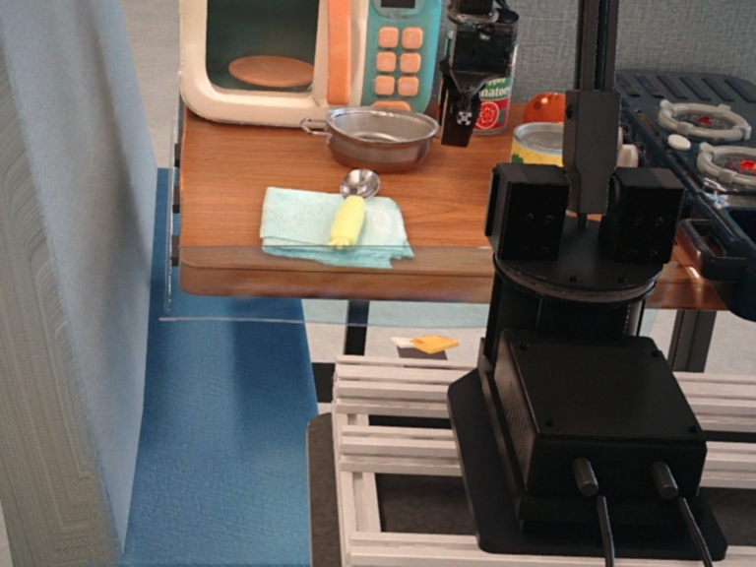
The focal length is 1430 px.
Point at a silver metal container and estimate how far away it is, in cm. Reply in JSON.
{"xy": [359, 145], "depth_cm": 120.1}
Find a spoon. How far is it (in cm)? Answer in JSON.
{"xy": [340, 233], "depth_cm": 104.1}
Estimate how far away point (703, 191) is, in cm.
112.1
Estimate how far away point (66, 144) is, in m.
1.044
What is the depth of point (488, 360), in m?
0.849
